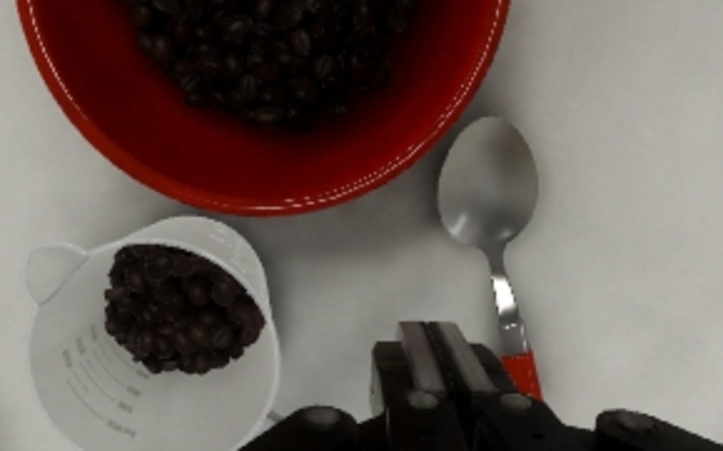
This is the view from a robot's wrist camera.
How far back from the lens is the point at (195, 95)?
[A] 0.262 metres
[B] 0.400 metres
A
Please report the distance between the lens and the spoon at (469, 183).
[A] 0.994 metres
[B] 0.288 metres
[C] 0.155 metres
[D] 0.535 metres
B
Find the depth of the clear measuring cup at (118, 350).
[A] 0.274 metres
[B] 0.412 metres
A
Estimate the camera's range to the point at (347, 66).
[A] 0.144 metres
[B] 0.078 metres
[C] 0.265 metres
[D] 0.488 metres
C
